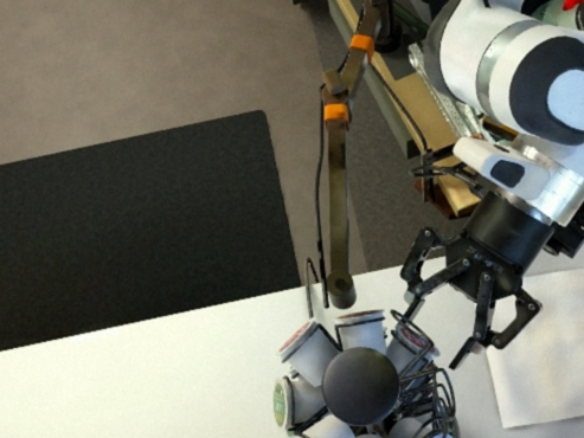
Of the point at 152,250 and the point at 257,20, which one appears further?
the point at 257,20

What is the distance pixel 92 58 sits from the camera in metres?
2.444

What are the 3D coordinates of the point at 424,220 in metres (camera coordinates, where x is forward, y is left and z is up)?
(2.057, -0.334, -0.004)

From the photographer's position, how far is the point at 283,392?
735 mm

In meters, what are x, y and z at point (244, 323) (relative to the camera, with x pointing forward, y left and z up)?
(1.095, 0.063, -0.140)

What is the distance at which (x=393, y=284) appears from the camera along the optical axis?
108.6 centimetres

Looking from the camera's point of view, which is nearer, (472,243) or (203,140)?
(472,243)

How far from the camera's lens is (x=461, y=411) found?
100.4 centimetres

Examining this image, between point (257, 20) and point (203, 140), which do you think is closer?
point (203, 140)

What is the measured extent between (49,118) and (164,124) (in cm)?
34.7

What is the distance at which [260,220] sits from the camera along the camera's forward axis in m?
2.124

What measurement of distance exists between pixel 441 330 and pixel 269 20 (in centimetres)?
156.0

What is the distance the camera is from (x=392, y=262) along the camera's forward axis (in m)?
2.023

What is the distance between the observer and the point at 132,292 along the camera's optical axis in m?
2.094

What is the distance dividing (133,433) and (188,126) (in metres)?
1.339

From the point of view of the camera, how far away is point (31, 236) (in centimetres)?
220.9

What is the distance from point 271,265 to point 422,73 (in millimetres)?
843
